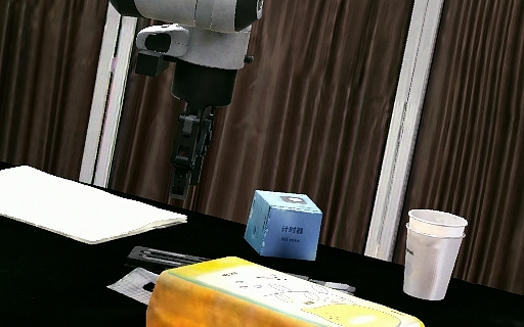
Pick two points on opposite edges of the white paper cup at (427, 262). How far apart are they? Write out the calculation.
True size ~ 6.1 cm
Edges: (405, 259), (453, 267)
Size in pixels = sqrt((453 - 405)**2 + (267 - 259)**2) = 49 px
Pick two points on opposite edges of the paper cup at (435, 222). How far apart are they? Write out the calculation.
True size ~ 6.8 cm
Edges: (410, 218), (463, 228)
Size in pixels = sqrt((463 - 410)**2 + (228 - 218)**2) = 54 px
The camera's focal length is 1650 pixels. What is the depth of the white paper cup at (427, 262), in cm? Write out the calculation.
Depth = focal length * true size / size in pixels = 1650 * 6.1 / 49 = 205.4 cm
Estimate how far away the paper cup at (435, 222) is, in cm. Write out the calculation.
Depth = focal length * true size / size in pixels = 1650 * 6.8 / 54 = 207.8 cm
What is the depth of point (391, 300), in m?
2.05
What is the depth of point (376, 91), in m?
2.67
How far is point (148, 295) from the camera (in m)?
1.78
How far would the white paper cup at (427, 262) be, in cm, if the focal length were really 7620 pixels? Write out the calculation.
Depth = focal length * true size / size in pixels = 7620 * 6.1 / 49 = 948.6 cm
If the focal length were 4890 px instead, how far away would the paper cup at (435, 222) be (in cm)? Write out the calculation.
Depth = focal length * true size / size in pixels = 4890 * 6.8 / 54 = 615.8 cm
